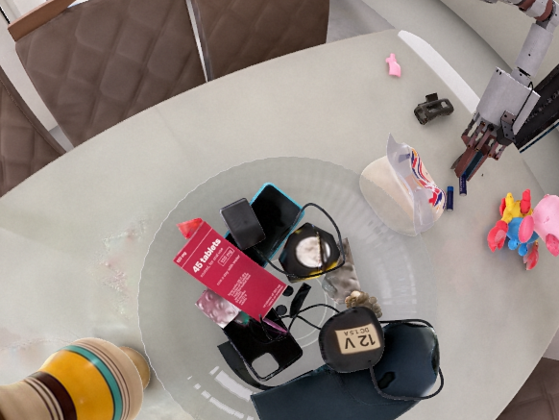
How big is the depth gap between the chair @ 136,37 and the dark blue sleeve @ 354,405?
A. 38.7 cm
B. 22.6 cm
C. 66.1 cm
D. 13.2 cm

B. 22.6 cm

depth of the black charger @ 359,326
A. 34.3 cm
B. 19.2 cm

A. 34.3 cm

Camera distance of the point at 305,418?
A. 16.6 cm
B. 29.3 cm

B. 29.3 cm

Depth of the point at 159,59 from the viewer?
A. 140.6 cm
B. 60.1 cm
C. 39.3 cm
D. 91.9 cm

B. 60.1 cm

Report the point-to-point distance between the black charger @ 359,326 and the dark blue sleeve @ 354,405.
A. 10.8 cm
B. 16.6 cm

A. 10.8 cm

